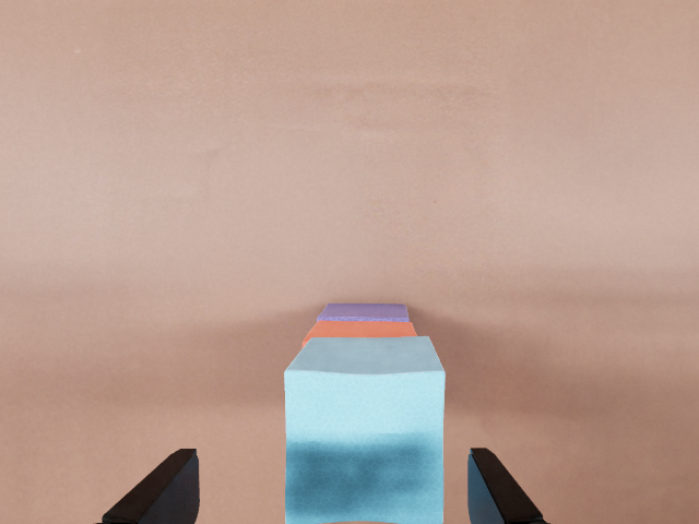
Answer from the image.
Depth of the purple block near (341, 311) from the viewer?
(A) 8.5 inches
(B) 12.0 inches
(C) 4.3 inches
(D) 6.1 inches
(B) 12.0 inches
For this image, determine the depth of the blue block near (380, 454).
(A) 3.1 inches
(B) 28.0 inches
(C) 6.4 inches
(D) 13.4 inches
(C) 6.4 inches
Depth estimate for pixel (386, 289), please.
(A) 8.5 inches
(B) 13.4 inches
(B) 13.4 inches
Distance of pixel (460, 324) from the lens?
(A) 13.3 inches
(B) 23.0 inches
(A) 13.3 inches
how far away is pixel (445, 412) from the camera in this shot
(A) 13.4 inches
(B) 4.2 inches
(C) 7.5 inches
(A) 13.4 inches
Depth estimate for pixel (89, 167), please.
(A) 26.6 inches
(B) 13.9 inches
(B) 13.9 inches
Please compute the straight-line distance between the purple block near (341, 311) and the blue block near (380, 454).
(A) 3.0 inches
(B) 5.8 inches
(B) 5.8 inches
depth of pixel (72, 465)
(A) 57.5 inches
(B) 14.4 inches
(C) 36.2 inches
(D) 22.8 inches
(B) 14.4 inches
